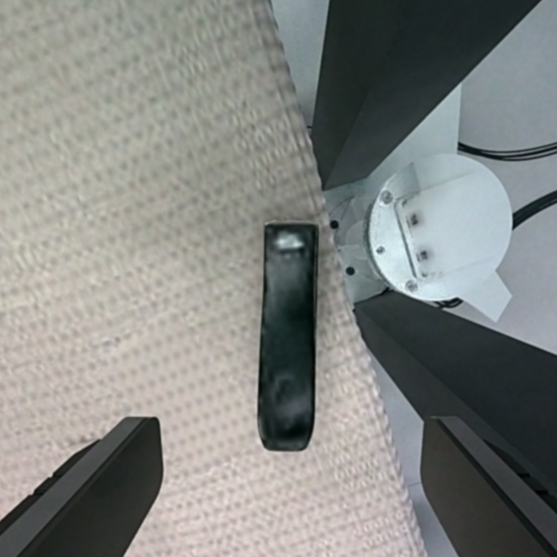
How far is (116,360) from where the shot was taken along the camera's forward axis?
18.2 centimetres

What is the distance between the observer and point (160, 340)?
179 millimetres

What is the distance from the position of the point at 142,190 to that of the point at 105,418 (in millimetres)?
149

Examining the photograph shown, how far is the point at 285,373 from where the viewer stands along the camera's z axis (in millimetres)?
128

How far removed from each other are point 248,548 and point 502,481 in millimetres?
225

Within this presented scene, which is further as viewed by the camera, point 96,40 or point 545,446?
point 545,446

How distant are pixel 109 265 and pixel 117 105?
9.0 cm

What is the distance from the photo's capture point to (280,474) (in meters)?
0.183

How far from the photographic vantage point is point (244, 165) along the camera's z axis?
166 mm

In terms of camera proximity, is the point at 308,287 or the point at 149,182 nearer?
the point at 308,287

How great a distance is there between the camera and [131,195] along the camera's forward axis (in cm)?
17.2

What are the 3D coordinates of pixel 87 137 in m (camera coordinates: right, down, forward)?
(-0.107, -0.078, 0.170)

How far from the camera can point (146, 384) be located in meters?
0.183

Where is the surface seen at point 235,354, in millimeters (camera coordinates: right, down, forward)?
(-27, 50, 177)

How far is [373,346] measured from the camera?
75.1 cm

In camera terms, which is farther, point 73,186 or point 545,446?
point 545,446

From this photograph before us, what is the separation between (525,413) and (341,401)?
217mm
